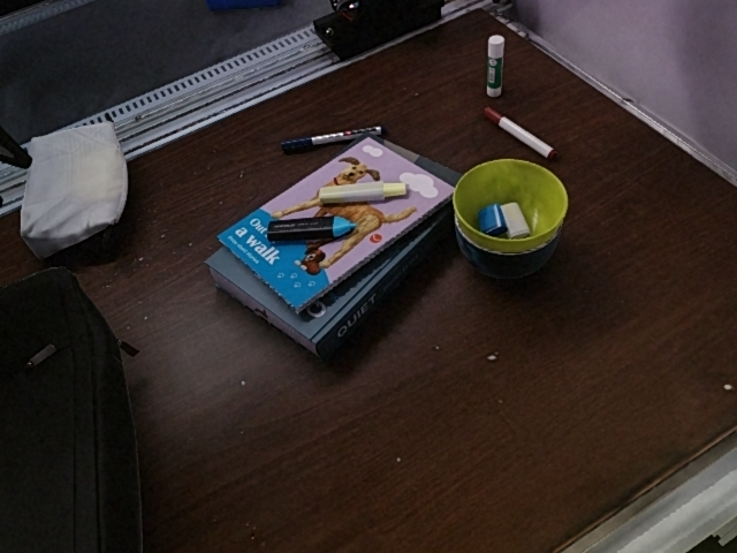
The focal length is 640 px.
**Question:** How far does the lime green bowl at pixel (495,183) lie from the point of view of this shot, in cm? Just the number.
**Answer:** 69.6

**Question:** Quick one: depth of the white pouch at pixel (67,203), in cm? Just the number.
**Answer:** 77.9

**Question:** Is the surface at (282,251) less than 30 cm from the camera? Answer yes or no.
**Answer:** No.

